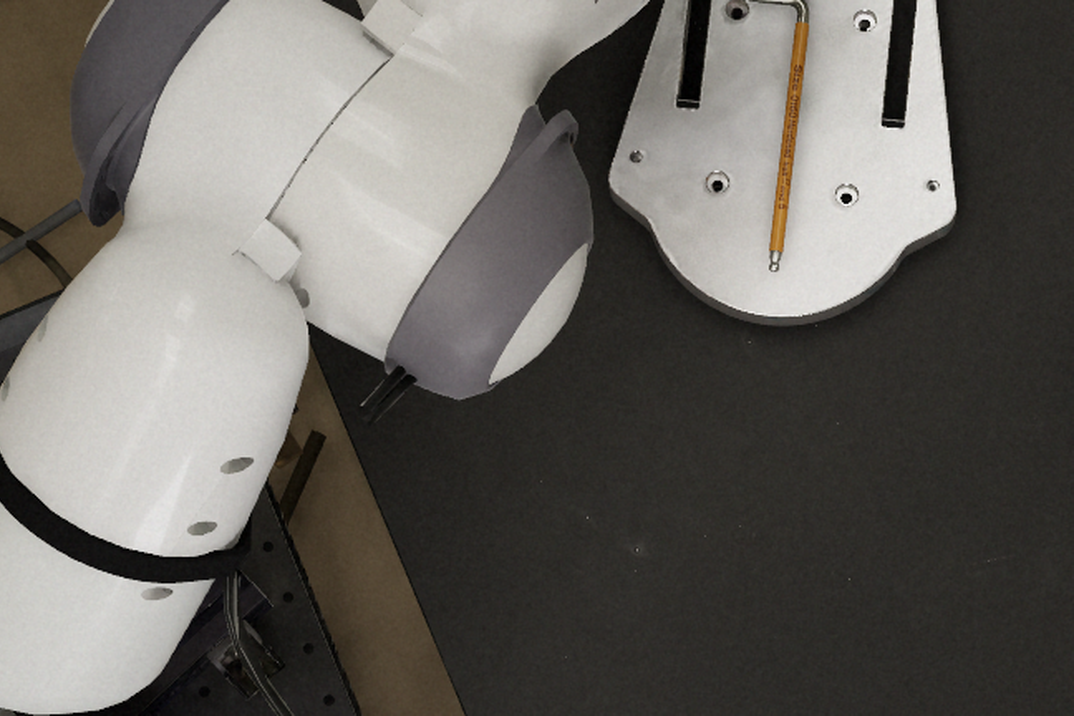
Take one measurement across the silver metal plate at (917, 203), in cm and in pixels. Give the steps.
Physical size ≈ 18.4 cm
Opposite edges: (611, 163), (953, 163)
Apparent size = 953 - 611 = 342 px
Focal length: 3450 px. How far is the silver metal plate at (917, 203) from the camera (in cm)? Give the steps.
Depth = focal length · physical size / apparent size = 3450 · 18.4 / 342 = 185.6 cm
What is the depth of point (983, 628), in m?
1.826
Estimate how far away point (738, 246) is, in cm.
186.6
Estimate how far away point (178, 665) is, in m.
1.811
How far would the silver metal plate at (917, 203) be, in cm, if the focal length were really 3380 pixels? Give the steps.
Depth = focal length · physical size / apparent size = 3380 · 18.4 / 342 = 181.8 cm
